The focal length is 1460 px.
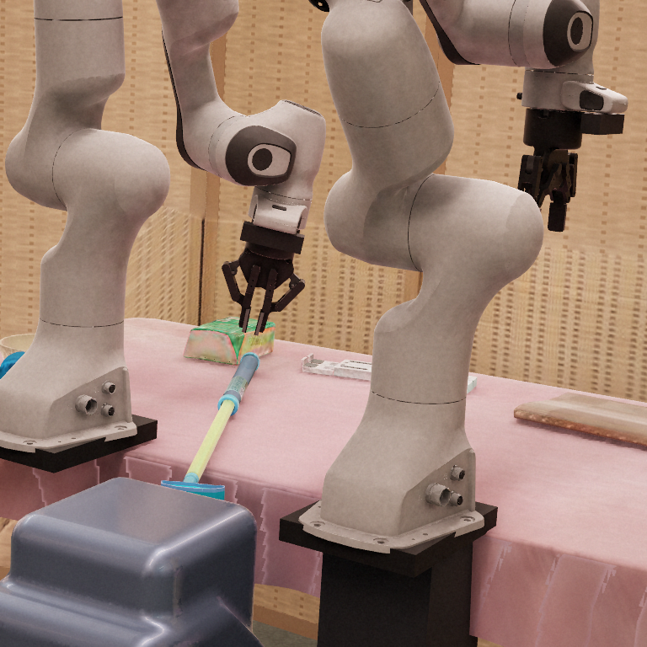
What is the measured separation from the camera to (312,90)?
9.320 feet

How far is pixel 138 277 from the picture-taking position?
3061 millimetres

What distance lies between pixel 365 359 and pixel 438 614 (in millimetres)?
903

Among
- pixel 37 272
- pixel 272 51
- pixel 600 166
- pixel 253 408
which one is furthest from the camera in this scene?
pixel 37 272

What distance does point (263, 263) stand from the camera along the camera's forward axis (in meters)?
2.183

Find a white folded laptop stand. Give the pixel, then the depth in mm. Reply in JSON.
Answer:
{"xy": [349, 365], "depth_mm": 2379}

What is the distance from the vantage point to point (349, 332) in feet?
9.431

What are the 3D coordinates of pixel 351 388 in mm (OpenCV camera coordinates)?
(44, 103, 2297)

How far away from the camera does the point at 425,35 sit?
269.2cm

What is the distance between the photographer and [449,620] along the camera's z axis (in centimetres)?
167.0

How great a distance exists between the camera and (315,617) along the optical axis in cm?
301.7

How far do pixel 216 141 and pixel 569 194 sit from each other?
19.78 inches

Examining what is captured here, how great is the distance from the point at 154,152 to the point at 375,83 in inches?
18.32

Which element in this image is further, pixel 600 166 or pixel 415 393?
pixel 600 166

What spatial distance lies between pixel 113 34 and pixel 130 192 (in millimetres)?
199

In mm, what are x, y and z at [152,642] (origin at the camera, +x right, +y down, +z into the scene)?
(-171, 317, 1454)

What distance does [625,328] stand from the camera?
103.42 inches

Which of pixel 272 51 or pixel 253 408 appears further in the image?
pixel 272 51
